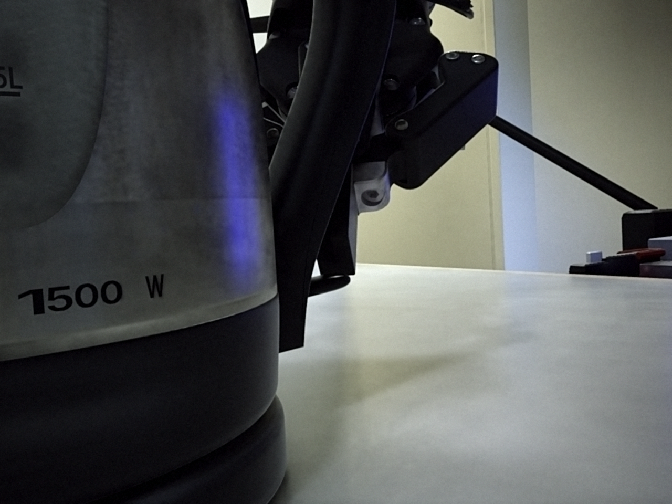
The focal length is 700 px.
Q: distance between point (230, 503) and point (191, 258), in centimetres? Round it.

Approx. 5 cm.

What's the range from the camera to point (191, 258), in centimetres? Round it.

Approx. 13 cm.

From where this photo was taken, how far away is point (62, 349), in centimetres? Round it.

Approx. 11 cm.

